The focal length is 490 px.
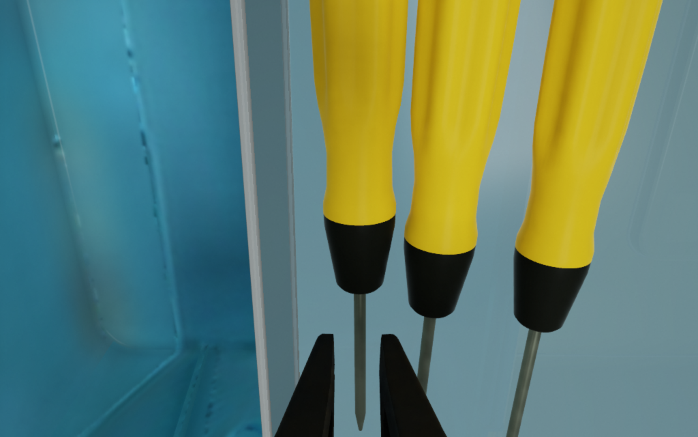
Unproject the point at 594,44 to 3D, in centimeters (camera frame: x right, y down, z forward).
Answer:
(4.2, -3.0, 8.4)

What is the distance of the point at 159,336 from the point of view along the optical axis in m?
0.22

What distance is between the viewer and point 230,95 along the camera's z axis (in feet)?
0.57

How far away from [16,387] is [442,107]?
16.8 centimetres

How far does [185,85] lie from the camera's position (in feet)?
0.57

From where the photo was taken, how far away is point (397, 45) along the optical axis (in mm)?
92

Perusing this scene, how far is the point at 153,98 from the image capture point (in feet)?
0.57

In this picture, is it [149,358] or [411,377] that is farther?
[149,358]

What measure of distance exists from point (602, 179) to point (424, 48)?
4.3cm

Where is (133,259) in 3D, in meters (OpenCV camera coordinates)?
(-0.089, 0.017, 0.201)

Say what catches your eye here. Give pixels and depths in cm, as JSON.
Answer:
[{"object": "yellow handled screwdriver", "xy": [612, 32], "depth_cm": 8.4}]

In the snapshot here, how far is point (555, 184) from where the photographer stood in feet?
0.32

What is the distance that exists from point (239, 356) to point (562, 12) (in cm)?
18.3

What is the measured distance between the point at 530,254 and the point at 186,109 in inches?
5.14

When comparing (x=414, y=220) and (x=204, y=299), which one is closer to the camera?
(x=414, y=220)

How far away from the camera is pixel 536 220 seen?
0.10 m

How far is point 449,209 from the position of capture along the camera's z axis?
10.0 centimetres

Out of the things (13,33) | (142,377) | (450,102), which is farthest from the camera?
(142,377)
